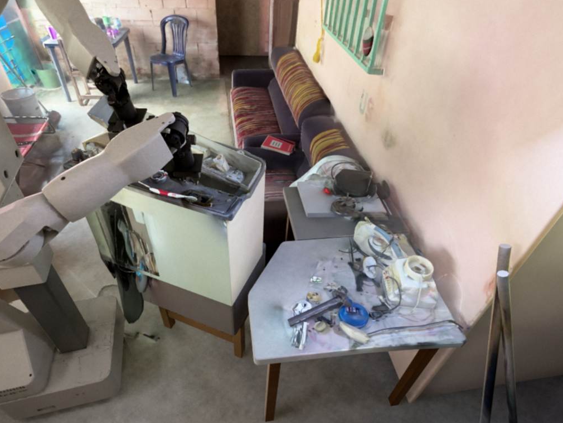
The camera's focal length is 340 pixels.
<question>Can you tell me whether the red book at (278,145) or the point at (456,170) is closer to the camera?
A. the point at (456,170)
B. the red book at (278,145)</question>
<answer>A. the point at (456,170)</answer>
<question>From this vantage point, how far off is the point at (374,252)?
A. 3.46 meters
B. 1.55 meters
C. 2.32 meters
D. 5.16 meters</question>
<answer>B. 1.55 meters</answer>
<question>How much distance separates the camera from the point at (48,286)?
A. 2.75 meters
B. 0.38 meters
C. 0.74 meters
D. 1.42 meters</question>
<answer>D. 1.42 meters</answer>
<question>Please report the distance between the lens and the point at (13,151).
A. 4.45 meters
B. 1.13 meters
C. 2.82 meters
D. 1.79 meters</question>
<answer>B. 1.13 meters</answer>
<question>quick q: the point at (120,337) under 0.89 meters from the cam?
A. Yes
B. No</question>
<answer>B. No</answer>
